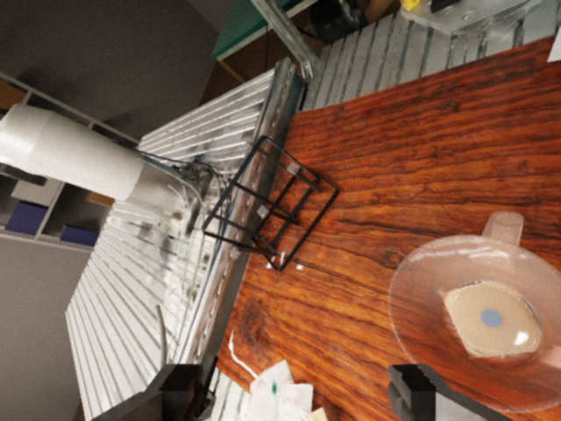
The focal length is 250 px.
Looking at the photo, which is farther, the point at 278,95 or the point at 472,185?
the point at 278,95

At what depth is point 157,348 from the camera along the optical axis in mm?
569

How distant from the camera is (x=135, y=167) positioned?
0.584 meters

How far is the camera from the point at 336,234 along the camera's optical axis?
1.429 feet

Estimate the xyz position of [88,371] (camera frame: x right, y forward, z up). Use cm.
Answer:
(-63.0, 80.4, -52.6)

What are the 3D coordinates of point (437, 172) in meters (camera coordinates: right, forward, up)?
(0.229, 0.357, 0.055)

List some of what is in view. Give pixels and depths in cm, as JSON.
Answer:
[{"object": "black cup rack", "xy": [263, 211], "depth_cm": 36.2}]

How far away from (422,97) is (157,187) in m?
0.600

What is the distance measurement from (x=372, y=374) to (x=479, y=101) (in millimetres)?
409

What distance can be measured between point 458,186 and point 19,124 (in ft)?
2.443

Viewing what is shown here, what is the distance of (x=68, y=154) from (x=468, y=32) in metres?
0.764

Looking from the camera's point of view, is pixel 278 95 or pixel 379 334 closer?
pixel 379 334

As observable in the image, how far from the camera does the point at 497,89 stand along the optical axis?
1.120 feet

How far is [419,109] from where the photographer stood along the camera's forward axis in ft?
1.346

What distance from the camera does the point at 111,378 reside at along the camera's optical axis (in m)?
0.673

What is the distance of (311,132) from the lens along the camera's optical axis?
56.7 centimetres

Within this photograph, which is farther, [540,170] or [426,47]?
[426,47]

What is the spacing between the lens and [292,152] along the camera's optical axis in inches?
23.06
